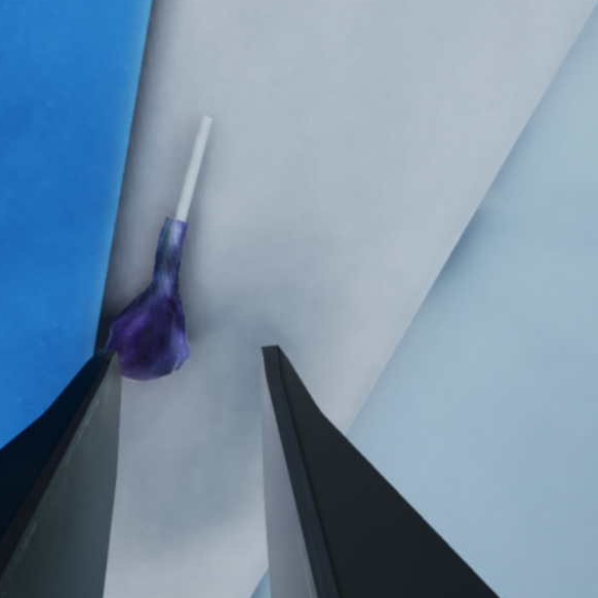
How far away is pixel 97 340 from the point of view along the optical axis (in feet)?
0.449

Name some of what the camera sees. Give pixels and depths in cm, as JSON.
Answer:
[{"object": "purple lollipop", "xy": [154, 329], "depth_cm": 12.0}]

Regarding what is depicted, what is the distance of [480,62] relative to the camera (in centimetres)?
14.8

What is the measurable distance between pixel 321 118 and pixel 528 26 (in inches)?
2.80

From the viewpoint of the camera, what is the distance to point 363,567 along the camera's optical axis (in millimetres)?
60

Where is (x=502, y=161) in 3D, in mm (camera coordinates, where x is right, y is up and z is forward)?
(68, 48, 168)

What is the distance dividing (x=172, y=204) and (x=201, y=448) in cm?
10.0

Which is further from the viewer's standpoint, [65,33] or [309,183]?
[309,183]

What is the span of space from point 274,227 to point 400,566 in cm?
10.5

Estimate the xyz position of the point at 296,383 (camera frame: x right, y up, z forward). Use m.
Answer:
(-0.002, -0.019, 0.097)

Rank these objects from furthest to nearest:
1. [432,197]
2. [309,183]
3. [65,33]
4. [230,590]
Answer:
[230,590]
[432,197]
[309,183]
[65,33]

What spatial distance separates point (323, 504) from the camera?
0.069 m

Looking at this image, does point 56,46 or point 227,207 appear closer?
point 56,46

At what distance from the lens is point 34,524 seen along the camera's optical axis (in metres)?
0.059

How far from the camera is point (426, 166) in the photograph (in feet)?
0.515

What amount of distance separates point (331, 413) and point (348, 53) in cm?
13.4

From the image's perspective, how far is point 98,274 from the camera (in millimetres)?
117

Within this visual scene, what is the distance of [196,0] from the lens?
10.9 centimetres
